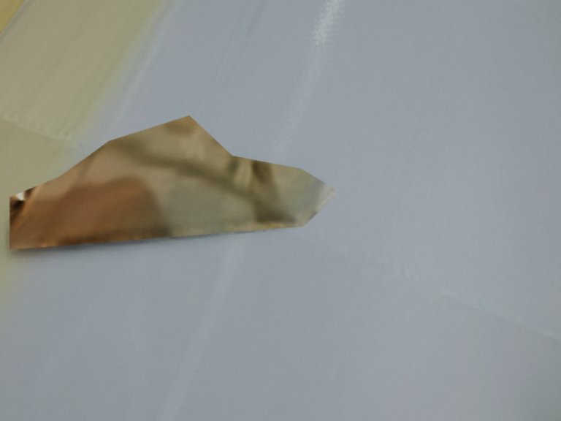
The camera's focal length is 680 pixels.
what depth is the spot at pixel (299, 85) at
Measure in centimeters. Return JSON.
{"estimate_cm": 26.6}

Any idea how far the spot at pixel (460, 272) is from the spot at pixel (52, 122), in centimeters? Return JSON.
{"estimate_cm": 15.4}

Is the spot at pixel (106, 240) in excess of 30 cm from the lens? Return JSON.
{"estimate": false}

